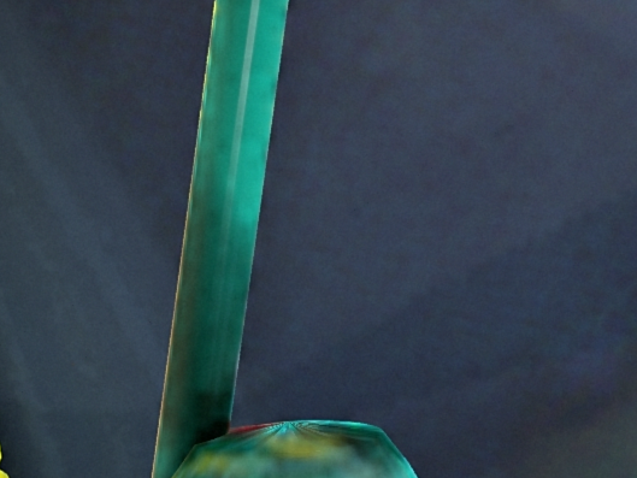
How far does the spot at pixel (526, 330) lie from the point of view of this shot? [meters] It's about 0.190 m away.
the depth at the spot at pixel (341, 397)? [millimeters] Close to 192 mm.
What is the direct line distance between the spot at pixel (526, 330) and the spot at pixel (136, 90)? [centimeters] Looks like 5.0 cm.
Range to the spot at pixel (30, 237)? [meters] That's 0.193 m.
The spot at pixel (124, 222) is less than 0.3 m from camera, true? yes
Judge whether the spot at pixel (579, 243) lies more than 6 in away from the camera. yes
